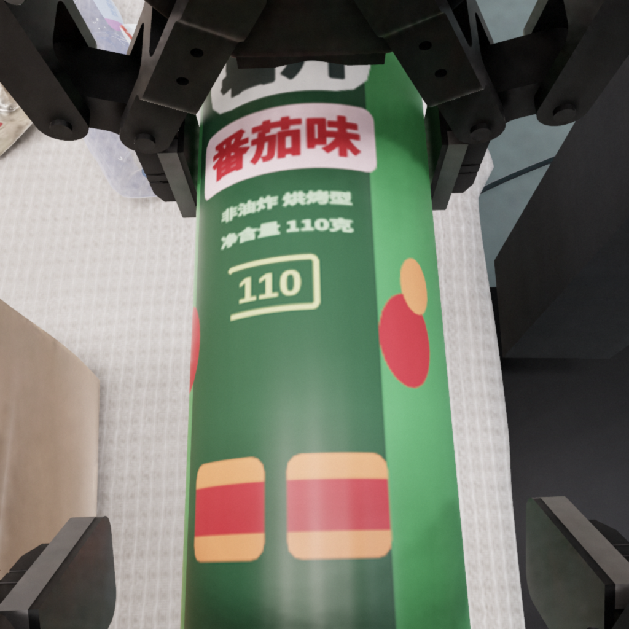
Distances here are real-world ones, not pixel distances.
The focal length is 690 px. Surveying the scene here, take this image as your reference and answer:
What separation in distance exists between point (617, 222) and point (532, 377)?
1.678ft

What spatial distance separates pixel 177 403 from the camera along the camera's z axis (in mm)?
441

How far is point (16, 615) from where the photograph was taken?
4.05 inches

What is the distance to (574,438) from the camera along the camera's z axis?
1002 mm

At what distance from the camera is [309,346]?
14.7 cm

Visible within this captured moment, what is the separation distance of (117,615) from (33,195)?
0.292 metres

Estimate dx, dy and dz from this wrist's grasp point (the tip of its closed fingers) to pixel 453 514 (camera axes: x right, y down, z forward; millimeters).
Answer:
(30, -4, 5)

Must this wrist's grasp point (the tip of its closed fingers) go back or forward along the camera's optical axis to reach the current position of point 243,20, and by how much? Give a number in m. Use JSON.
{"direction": "back", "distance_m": 0.027}

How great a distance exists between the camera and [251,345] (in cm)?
15.1

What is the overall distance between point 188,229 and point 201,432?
0.346 metres

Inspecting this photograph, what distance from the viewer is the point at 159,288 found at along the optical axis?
0.469 m

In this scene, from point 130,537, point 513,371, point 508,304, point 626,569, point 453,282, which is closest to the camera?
point 626,569

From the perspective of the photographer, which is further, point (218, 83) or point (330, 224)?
point (218, 83)

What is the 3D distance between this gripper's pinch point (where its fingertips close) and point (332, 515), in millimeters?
14

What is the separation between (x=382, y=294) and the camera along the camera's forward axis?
15.5 centimetres

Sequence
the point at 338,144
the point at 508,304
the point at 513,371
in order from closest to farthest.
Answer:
the point at 338,144 < the point at 508,304 < the point at 513,371

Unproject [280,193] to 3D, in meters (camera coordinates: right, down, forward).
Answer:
(-0.008, -0.028, 0.161)

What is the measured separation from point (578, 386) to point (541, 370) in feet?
0.189

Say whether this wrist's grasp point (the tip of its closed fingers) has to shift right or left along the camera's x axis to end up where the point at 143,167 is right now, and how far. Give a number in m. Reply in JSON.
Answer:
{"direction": "left", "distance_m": 0.047}

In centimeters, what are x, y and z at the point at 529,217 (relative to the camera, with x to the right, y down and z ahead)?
(24.8, -11.3, 79.3)

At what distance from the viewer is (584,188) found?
2.062 ft

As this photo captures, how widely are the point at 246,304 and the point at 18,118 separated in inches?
15.95

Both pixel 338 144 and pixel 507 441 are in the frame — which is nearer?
pixel 338 144

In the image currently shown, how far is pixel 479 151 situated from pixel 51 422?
10.40 inches

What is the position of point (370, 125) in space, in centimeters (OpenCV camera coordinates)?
(1.4, -4.7, 17.0)

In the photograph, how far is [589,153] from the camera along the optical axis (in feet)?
2.022

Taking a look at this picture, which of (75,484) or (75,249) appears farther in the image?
(75,249)
